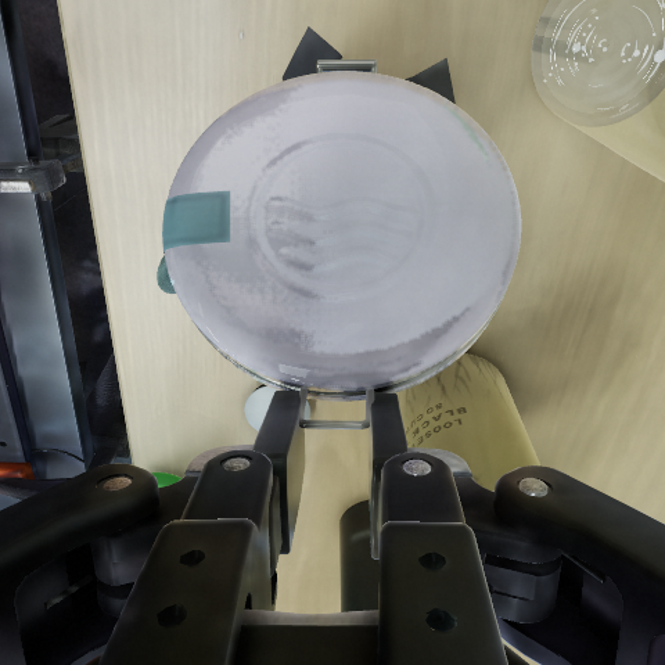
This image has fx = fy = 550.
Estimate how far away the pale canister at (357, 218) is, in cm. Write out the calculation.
Physical size ~ 9.1 cm
Opposite edges: (221, 355), (464, 112)
Size in the image = sqrt((464 - 221)**2 + (355 - 112)**2) = 344 px
Distance from the camera = focal length * physical size / size in the image = 550 * 9.1 / 344 = 14.5 cm
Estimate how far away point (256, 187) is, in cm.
14.3
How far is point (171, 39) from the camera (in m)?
0.30
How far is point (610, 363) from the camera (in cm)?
41.8
